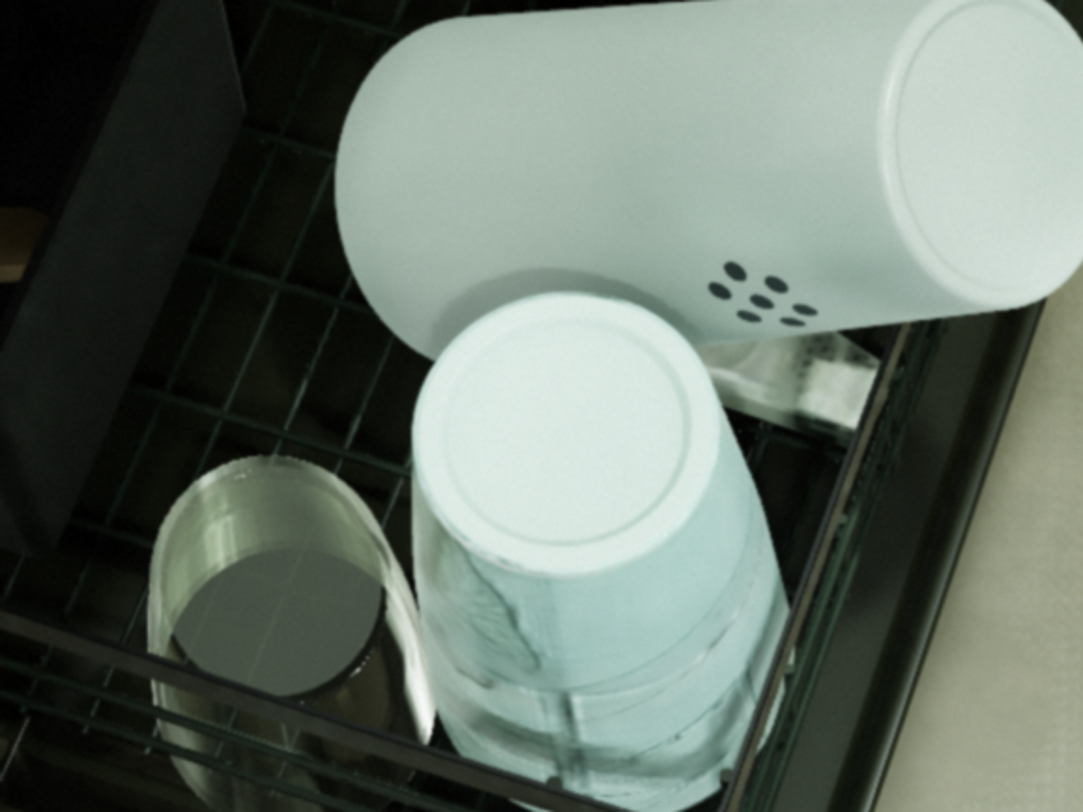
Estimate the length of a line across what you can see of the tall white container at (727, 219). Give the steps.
Real size: about 7.6 cm
Endpoints: (712, 0), (736, 342)
Apparent size = sqrt((736 - 712)^2 + (342 - 0)^2) = 343 px
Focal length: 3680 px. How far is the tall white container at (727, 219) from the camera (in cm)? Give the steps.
Distance from the camera = focal length * real size / apparent size = 3680 * 7.6 / 343 = 81.5 cm
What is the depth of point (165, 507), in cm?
94.6
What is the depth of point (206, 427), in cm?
95.5
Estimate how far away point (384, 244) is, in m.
0.876
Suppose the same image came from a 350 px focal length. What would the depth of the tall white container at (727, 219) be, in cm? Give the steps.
Distance from the camera = focal length * real size / apparent size = 350 * 7.6 / 343 = 7.8 cm
